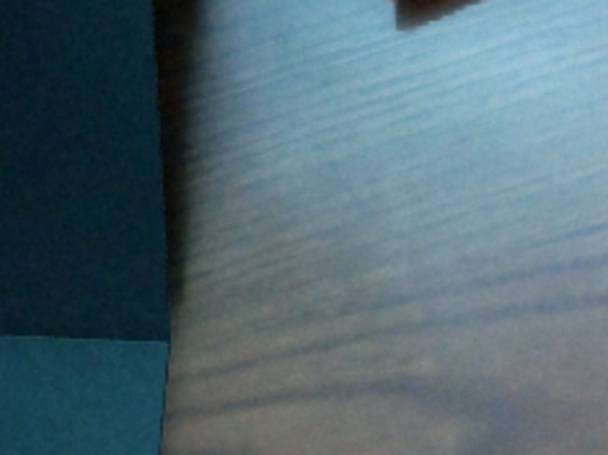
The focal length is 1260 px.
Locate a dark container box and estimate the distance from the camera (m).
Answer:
[11, 73], 0.475 m

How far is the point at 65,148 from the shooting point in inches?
18.82

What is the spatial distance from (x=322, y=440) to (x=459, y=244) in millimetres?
90

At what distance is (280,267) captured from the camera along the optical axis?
1.613 ft

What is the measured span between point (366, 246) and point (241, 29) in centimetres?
10.6

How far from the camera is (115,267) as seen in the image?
1.596 feet

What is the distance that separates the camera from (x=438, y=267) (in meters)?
0.480

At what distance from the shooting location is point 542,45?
0.490 meters

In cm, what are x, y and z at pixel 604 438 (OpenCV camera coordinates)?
(10.6, 7.4, 45.6)

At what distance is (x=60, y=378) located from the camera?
49.6 cm

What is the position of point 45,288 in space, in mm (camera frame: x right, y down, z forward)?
(-102, 24, 495)

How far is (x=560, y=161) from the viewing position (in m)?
0.480

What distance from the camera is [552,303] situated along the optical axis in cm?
46.9
